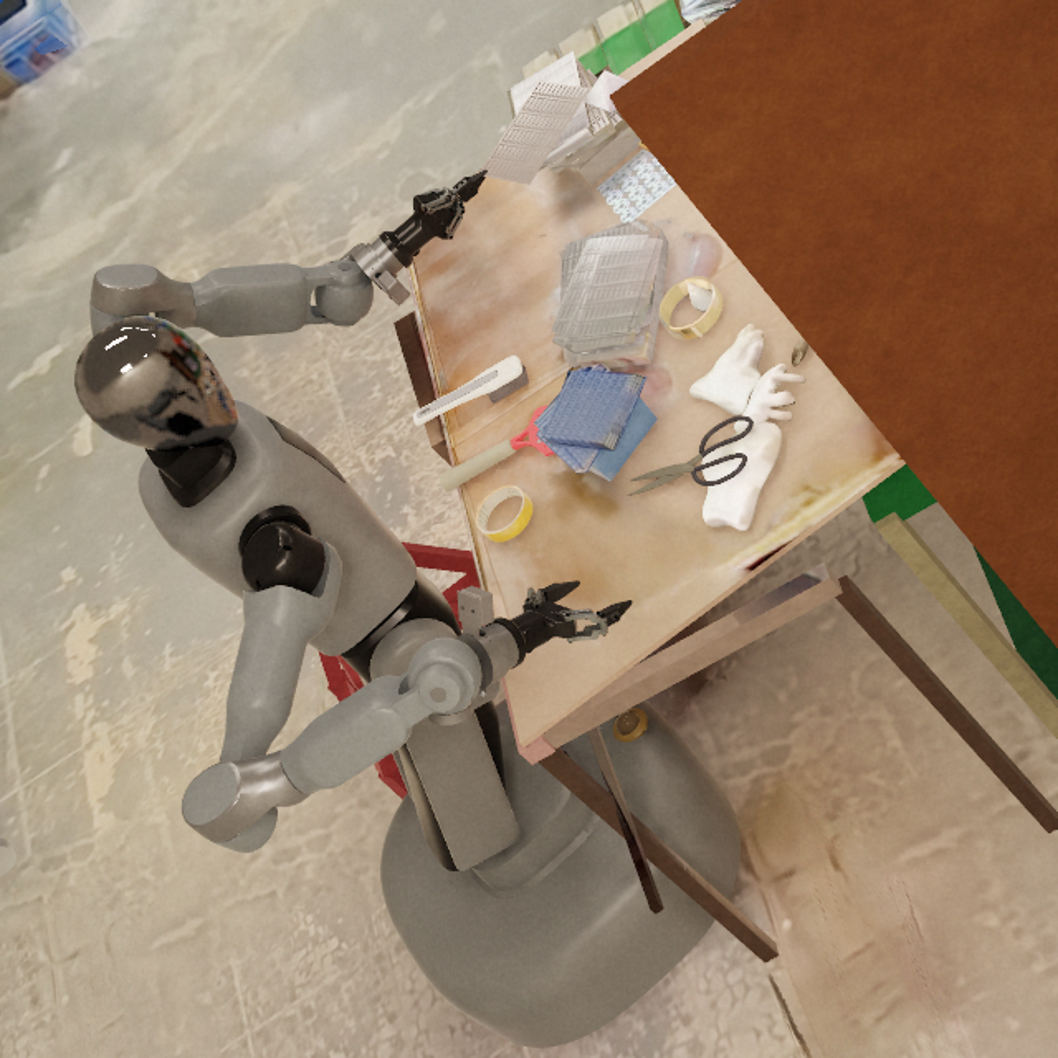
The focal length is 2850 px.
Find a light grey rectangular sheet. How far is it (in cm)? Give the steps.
Pixel: (541, 114)
Edge pixels: (503, 180), (565, 84)
Apparent span = sqrt((565 - 503)**2 + (180 - 84)**2) = 114 px
Physical span ~ 19.1 cm
Distance = focal length * physical span / apparent span = 2850 * 19.1 / 114 = 477.5 cm
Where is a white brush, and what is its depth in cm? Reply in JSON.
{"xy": [495, 382], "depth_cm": 440.0}
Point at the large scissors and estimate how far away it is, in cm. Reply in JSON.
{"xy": [671, 471], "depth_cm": 411.0}
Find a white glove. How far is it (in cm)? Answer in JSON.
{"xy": [767, 395], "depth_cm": 406.4}
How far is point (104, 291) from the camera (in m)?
4.390
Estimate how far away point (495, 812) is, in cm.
444.2
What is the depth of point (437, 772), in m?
4.344
